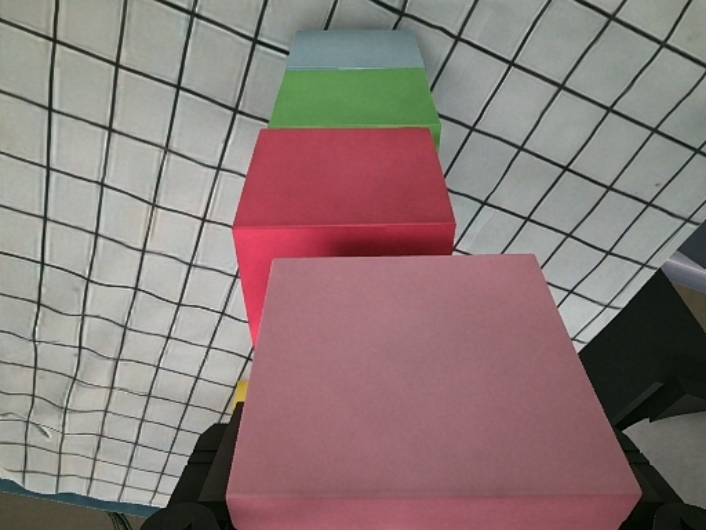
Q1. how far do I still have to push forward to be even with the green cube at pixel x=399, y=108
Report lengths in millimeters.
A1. 129 millimeters forward.

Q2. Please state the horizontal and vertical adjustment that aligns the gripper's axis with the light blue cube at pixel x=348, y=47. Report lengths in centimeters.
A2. Move 1.6 centimeters left and 11.1 centimeters up.

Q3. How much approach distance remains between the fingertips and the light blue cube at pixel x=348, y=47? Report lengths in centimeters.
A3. Something like 20.7 centimeters.

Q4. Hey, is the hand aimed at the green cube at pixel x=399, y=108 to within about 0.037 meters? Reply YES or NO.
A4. NO

